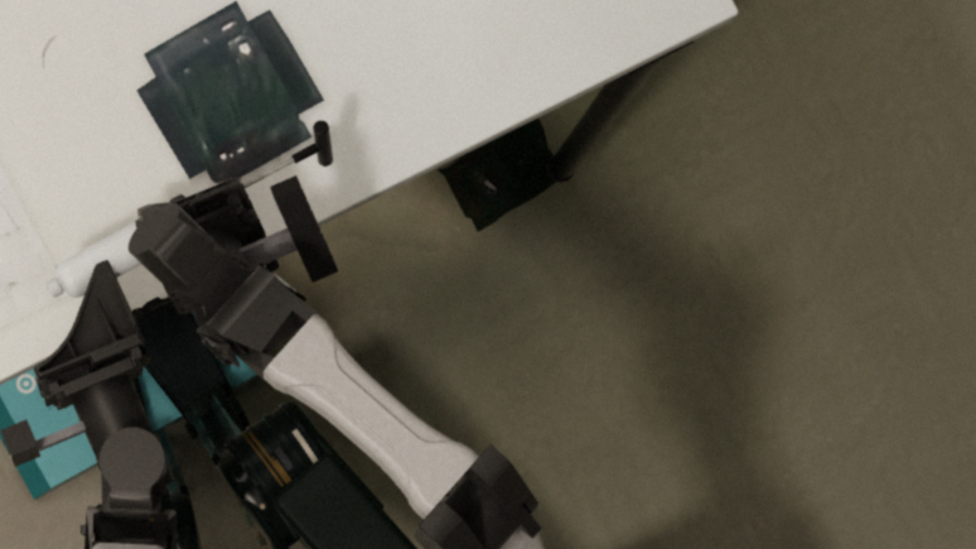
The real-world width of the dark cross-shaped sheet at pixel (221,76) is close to fifteen centimetres.
